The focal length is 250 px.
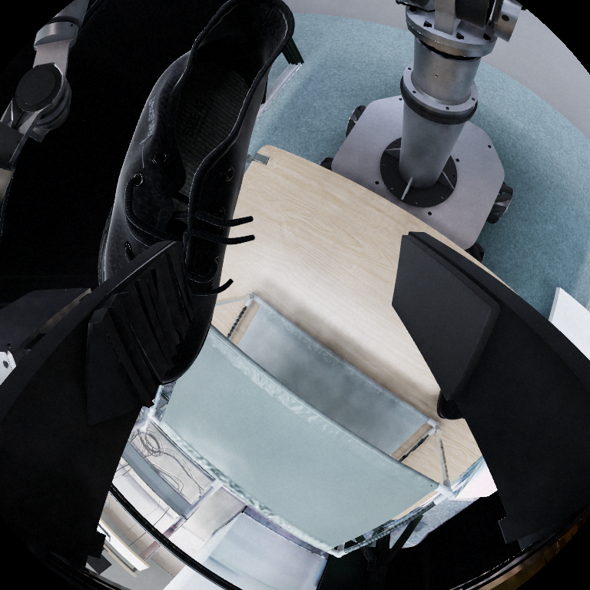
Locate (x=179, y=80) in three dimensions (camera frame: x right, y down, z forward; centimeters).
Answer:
(-6.1, -11.4, 9.0)

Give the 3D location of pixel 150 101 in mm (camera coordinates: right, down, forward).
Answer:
(-78, -105, 94)

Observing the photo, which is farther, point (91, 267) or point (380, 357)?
point (91, 267)

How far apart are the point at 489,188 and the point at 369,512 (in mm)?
884

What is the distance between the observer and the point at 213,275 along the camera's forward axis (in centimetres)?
13.5

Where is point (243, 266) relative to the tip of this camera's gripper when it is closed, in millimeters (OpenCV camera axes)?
(-107, -52, 442)

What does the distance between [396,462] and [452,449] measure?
0.284 m

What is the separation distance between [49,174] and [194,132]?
1.113 meters

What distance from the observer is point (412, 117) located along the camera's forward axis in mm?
353

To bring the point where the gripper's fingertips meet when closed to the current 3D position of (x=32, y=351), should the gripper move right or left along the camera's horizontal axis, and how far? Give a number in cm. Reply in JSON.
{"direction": "left", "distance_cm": 4.5}

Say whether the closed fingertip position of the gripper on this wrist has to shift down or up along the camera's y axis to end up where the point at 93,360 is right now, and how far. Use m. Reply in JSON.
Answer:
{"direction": "down", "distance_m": 0.019}

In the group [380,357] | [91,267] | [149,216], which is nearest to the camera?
[149,216]

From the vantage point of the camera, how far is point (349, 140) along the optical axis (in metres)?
0.719

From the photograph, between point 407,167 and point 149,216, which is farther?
point 407,167

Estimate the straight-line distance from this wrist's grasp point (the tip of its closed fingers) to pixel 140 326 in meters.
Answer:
0.049

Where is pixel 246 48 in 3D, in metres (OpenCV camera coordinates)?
(-0.034, -0.171, 0.115)

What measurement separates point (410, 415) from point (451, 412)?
9.1 centimetres

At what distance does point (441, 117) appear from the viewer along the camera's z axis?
0.976ft

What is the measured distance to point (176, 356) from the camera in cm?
16.5

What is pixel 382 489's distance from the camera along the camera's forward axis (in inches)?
10.39

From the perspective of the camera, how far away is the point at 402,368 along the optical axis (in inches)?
16.96

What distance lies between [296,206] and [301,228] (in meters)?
0.047

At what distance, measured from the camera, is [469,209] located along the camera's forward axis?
61.4cm

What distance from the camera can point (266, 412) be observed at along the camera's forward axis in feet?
1.024

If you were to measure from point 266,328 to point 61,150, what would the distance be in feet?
3.638

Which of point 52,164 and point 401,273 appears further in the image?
point 52,164

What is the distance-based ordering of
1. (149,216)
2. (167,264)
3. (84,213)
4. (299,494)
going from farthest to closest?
1. (84,213)
2. (299,494)
3. (149,216)
4. (167,264)
